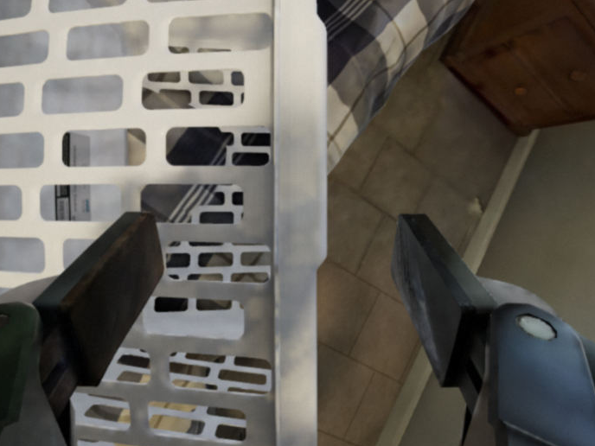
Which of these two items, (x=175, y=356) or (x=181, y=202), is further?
(x=181, y=202)

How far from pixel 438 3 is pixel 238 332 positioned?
0.79m

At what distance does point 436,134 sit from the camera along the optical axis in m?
1.55

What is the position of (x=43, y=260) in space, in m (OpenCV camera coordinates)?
(-0.244, 0.034, 0.324)

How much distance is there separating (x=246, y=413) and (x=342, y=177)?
1.25 metres

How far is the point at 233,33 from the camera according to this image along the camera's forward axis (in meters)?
0.50

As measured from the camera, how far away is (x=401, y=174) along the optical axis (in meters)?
1.51

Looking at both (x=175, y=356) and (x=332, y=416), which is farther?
(x=332, y=416)

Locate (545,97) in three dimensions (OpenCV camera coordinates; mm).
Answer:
(1062, -543, 1384)

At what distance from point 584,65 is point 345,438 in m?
1.74

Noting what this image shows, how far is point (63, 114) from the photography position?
0.19 meters

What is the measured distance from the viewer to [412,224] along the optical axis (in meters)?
0.09

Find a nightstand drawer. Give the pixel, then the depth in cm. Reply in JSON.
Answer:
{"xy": [578, 65], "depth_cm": 117.9}

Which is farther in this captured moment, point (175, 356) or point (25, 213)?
point (175, 356)

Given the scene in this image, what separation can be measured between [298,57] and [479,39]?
1538mm

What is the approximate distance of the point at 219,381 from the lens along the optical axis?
44.2 centimetres

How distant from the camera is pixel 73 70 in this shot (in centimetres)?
19.2

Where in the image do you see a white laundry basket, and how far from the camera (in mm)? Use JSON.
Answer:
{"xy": [34, 147], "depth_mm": 300}

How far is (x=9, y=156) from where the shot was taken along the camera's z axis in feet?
0.89
